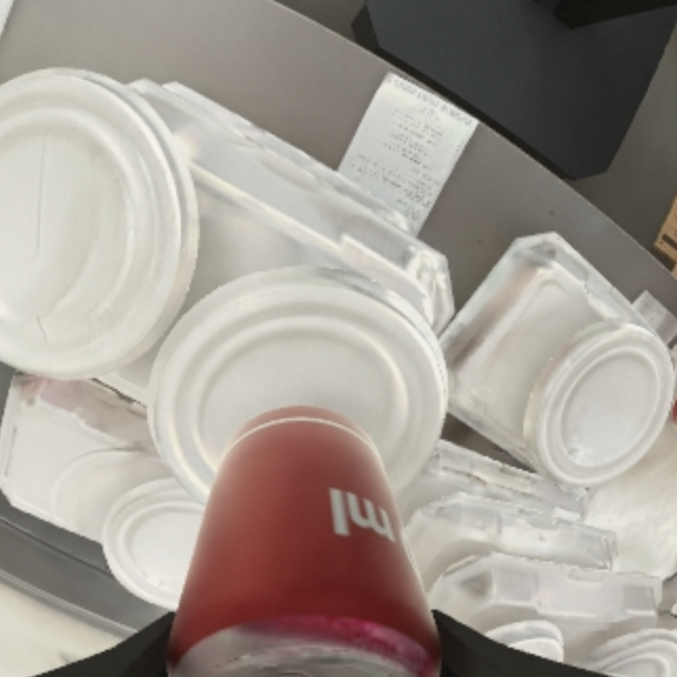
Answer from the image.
<question>Find the real distance, not the image one, between the red can at pixel (326, 642) and pixel (472, 570). Reply in plain English.</question>
<answer>Somewhere around 246mm.</answer>
<question>Depth of the red can at pixel (326, 642) from the viewer? Reply in plain English.</question>
<answer>88mm, roughly.</answer>
<question>How far are pixel (276, 642) and pixel (646, 291) from each other? Reply in plain English.</question>
<answer>My estimate is 470mm.</answer>
<question>camera distance: pixel (472, 570) less than pixel (446, 240)? (Y/N)</question>
<answer>Y</answer>
<question>Which is further into the scene, pixel (326, 385) or pixel (270, 465)? Reply in plain English.</question>
<answer>The more distant is pixel (326, 385).</answer>
